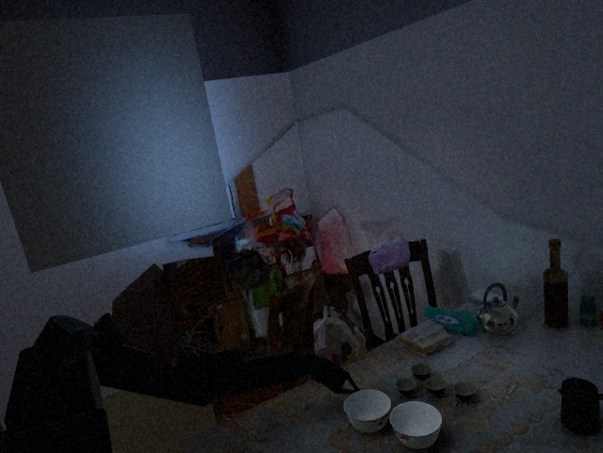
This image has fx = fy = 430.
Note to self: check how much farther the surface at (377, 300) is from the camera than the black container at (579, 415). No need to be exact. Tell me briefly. Estimated 1.0 m.
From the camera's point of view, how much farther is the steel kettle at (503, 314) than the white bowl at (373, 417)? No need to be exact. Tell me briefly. Close to 0.3 m.
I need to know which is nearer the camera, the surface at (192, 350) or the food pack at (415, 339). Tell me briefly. The food pack at (415, 339), I think.
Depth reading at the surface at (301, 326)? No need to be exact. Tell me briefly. Around 2.0 m.
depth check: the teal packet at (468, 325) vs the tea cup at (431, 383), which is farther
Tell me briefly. The teal packet is the more distant one.
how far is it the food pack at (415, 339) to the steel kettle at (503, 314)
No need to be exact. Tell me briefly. Straight line: 0.3 m.
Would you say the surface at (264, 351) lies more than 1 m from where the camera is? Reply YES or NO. YES
